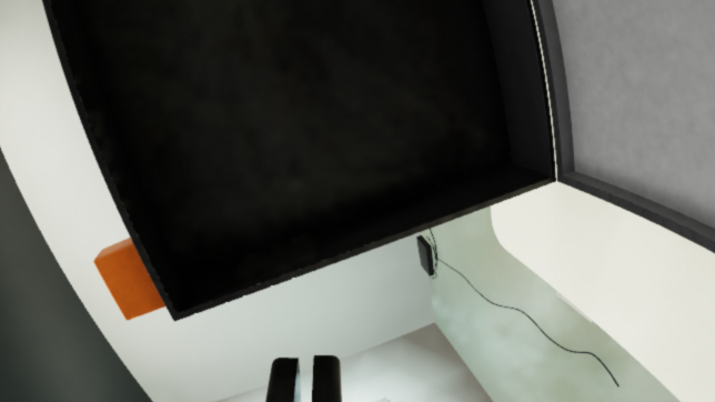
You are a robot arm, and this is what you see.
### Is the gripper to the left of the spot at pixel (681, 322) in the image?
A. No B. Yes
B

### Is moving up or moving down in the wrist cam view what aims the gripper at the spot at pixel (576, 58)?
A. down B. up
B

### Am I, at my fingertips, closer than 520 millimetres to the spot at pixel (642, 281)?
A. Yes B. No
A

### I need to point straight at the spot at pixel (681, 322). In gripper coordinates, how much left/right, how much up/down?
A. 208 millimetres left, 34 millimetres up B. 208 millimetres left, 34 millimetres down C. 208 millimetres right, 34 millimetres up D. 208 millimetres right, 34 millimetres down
D

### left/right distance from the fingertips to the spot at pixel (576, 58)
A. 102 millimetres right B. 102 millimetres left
A

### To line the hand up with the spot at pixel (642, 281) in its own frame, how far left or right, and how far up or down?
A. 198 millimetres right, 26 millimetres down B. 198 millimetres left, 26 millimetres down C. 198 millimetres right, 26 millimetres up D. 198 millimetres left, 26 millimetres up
A

